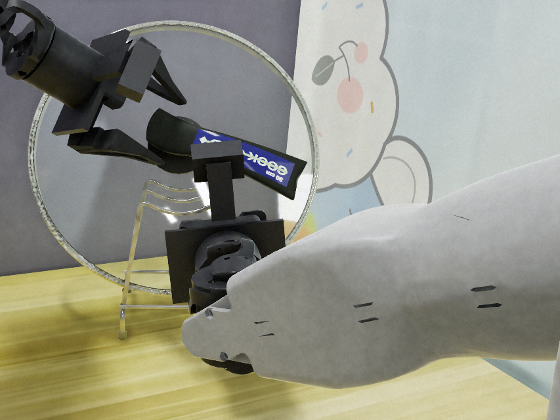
Which of these two is further from the camera: the spot at (281, 286), the silver wire lid rack located at (123, 336)?
The silver wire lid rack located at (123, 336).
What's the as-the-crow-flies distance from the silver wire lid rack located at (123, 336) to the spot at (161, 390)?
10.2 centimetres.
Give me the depth of the spot at (161, 390).
66.8 centimetres.
What is the depth value of the spot at (390, 263)?
41.3 centimetres.
Is it the case that the spot at (423, 370) is closer to the camera than the spot at (252, 0)? True or false?
True.
